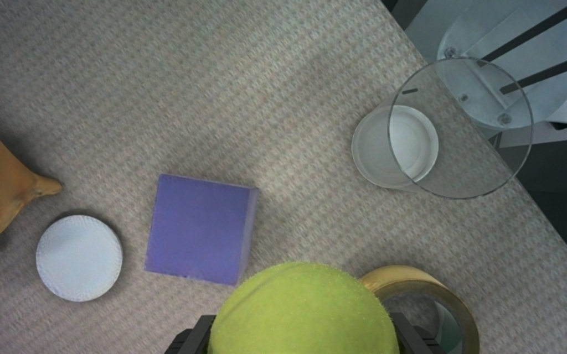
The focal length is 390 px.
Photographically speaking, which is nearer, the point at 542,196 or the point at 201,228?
the point at 201,228

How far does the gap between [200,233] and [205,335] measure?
0.17 meters

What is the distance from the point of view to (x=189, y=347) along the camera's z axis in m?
0.12

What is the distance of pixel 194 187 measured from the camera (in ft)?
0.94

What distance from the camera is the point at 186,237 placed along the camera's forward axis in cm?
28.7

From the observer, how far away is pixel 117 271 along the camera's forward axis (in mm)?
347

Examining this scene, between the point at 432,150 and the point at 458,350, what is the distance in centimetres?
16.6

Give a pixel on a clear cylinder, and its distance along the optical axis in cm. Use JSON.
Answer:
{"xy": [477, 121], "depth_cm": 26.2}

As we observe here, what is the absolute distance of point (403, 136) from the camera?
35.0 cm

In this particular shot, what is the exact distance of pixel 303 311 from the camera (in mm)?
112

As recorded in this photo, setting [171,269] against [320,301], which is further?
[171,269]

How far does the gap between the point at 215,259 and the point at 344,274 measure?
0.17 metres

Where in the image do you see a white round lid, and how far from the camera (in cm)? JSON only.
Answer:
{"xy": [83, 242], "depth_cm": 34.7}

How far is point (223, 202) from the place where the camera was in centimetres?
28.6

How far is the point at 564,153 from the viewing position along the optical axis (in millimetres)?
657

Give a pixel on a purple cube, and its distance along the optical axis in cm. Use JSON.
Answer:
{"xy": [220, 225], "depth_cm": 28.6}

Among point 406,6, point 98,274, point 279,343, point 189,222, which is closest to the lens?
point 279,343

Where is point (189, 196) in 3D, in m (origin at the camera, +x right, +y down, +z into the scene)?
(-0.069, 0.014, 0.286)

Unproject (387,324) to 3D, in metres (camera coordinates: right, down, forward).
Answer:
(0.032, 0.046, 0.122)

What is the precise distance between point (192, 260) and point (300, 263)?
172 millimetres
